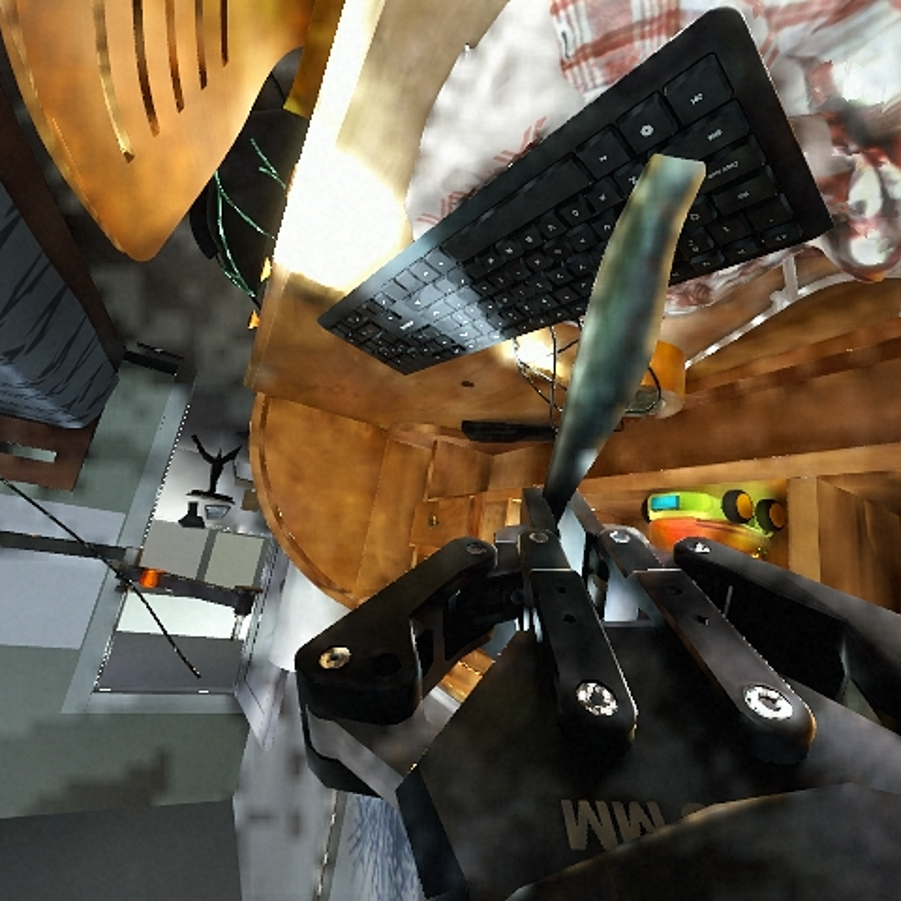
<question>In the left-right direction, how far is the white hanger at [785, 299] from the fingers (millimetres)? Use a full sentence.</question>
<answer>The left/right gap between the gripper fingers and the white hanger at [785, 299] measures 232 mm right.</answer>
<question>Tell me how far the end effector's fingertips are from the black keyboard at [535, 250]. Report lengths in millimetres. Use a full sentence.</question>
<answer>The black keyboard at [535, 250] lies roughly 215 mm from the fingertips.</answer>
<question>What vertical correction in the tool frame aligns the tool tip with the white hanger at [785, 299] (millimetres)? Use a full sentence.</question>
<answer>The TCP, moving up or down in the tool frame to center on the white hanger at [785, 299], needs to go 81 mm up.</answer>
<question>From the camera, how far is the white hanger at [785, 299] (millimetres)? Use a full sentence.</question>
<answer>Seen from the camera, the white hanger at [785, 299] lies at a depth of 359 mm.</answer>
